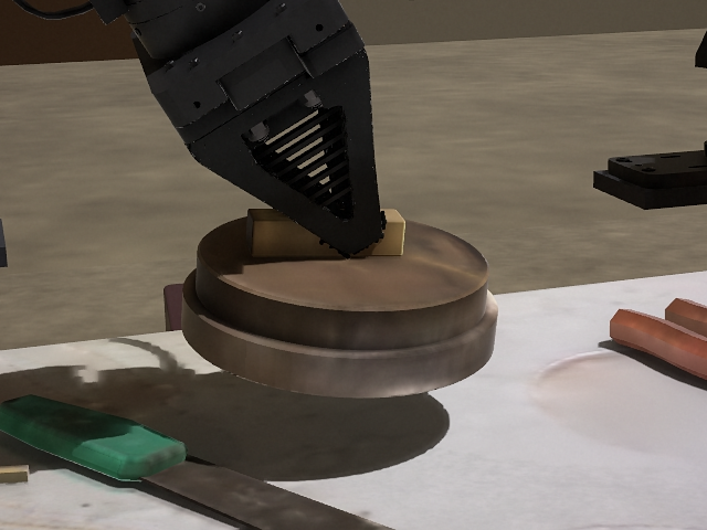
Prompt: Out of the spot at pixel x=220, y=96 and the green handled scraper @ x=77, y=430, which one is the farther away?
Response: The green handled scraper @ x=77, y=430 sits farther back.

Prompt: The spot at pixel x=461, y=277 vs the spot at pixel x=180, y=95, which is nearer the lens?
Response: Looks like the spot at pixel x=180, y=95.

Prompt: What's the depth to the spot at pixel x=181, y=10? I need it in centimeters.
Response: The camera is 44.2 cm from the spot at pixel x=181, y=10.

